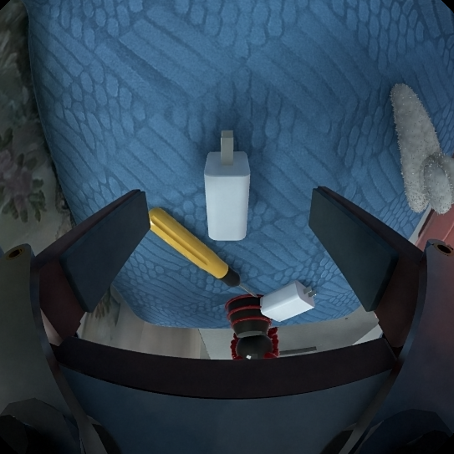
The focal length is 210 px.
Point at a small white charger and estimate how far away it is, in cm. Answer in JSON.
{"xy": [219, 174], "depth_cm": 10.4}
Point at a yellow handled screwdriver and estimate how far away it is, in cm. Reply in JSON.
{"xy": [177, 233], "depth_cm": 16.0}
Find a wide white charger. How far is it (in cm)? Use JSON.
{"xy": [295, 303], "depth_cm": 21.1}
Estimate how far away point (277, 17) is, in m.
0.07
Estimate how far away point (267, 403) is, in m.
0.02
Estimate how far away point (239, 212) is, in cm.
11.8
